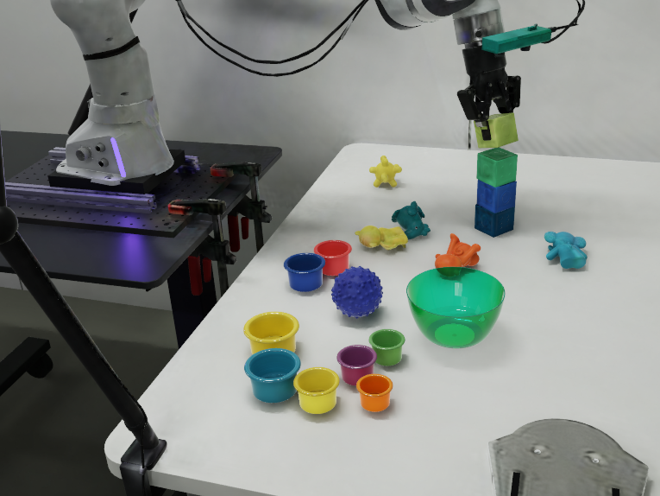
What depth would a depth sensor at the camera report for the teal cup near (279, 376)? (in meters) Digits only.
1.18
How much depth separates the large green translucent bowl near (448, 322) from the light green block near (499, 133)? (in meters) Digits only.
0.29
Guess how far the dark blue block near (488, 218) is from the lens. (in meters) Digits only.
1.54
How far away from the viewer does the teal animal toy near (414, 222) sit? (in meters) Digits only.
1.55
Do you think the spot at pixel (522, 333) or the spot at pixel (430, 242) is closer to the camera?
spot at pixel (522, 333)
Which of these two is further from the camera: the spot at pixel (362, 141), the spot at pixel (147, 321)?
spot at pixel (147, 321)
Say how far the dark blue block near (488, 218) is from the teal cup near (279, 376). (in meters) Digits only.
0.59
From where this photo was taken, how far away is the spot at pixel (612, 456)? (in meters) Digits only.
0.98
